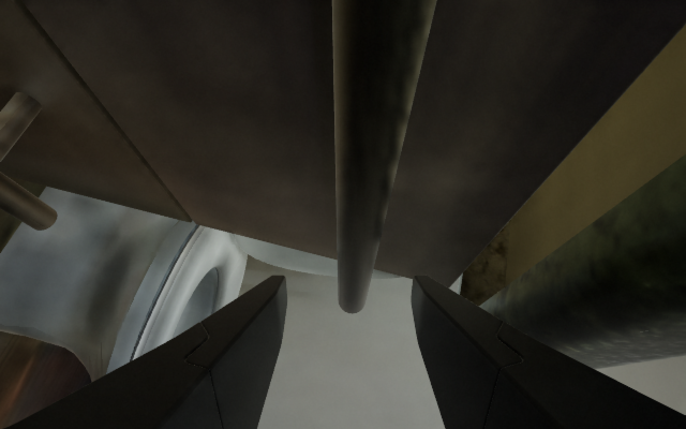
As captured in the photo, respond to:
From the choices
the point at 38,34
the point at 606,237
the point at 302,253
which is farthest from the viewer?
the point at 302,253

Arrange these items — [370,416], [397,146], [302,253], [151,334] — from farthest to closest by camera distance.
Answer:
[370,416] → [302,253] → [151,334] → [397,146]

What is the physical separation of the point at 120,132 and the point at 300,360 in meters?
1.237

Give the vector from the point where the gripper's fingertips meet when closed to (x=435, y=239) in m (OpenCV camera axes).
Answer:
(0.032, -0.012, 0.027)

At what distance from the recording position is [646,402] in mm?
56

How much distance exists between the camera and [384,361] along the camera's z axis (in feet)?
4.165

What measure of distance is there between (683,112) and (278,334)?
0.385 feet

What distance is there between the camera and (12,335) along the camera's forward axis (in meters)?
0.907

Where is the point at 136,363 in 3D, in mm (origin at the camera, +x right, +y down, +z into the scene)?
(-35, 25, 66)

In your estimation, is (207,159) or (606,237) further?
(207,159)

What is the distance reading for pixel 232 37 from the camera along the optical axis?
0.085 metres

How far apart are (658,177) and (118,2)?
111 mm

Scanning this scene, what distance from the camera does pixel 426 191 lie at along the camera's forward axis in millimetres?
119

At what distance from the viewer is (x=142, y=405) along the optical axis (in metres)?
0.055

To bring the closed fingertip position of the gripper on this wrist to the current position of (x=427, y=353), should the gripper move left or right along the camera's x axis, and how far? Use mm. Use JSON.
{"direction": "right", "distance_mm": 20}

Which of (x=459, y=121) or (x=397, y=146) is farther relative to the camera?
(x=459, y=121)

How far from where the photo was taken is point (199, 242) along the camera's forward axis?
0.780 m

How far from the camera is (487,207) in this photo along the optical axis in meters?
0.118

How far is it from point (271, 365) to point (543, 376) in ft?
0.213

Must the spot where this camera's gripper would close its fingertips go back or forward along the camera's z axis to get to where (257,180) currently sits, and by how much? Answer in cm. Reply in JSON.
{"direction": "forward", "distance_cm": 2.2}

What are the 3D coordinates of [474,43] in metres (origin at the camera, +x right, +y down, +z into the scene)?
(0.024, -0.031, 0.072)

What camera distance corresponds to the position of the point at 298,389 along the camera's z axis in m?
1.232

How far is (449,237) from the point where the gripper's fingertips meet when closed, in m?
0.045

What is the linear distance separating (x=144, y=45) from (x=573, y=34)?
0.091 m

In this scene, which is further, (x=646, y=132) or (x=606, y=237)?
(x=646, y=132)

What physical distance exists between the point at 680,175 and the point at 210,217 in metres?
0.172

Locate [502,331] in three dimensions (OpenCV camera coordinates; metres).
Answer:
(0.031, 0.023, 0.078)
